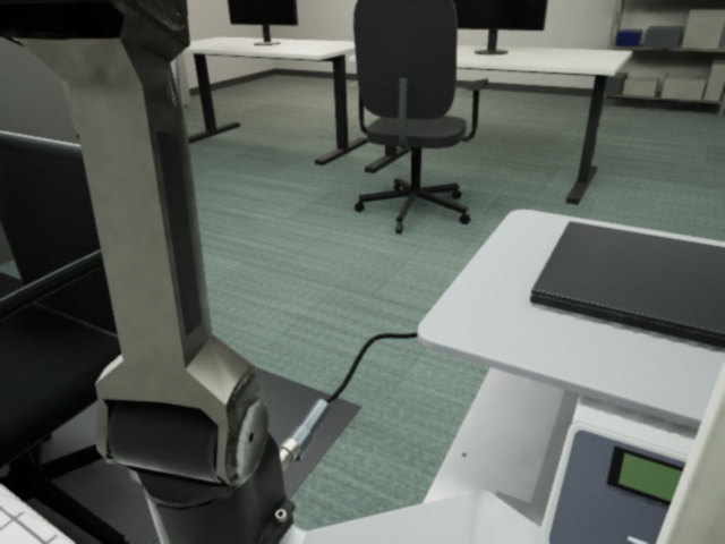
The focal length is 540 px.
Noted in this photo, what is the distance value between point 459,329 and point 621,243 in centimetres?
30.1

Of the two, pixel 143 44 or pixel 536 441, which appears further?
pixel 536 441

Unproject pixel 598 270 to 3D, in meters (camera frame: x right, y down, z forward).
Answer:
(0.296, -0.002, 0.680)

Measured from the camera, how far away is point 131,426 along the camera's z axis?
0.337m

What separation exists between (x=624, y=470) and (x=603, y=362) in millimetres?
119

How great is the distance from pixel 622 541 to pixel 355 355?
1.469 m

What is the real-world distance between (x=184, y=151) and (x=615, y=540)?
44.4cm

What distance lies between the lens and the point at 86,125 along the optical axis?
0.879 feet

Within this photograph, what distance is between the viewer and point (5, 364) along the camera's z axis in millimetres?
1164

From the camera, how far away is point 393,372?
5.925 ft

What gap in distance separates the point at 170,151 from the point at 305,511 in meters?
1.251

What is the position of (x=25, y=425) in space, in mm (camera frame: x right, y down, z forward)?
(-633, 288, 1018)

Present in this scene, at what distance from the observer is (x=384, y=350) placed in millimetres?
1910

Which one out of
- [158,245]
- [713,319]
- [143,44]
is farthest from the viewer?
[713,319]

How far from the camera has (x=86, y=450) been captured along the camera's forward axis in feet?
4.568

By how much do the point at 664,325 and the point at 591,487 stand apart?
21.5 cm

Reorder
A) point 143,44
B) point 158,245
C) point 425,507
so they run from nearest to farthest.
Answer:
point 143,44
point 158,245
point 425,507

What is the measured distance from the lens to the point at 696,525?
259mm

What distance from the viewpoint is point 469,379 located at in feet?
5.795

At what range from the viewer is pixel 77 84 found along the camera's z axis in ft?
0.854

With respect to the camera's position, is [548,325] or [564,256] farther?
[564,256]

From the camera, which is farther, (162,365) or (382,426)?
(382,426)

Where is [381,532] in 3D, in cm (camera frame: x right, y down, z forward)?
(1.7, 23.1, 48.1)
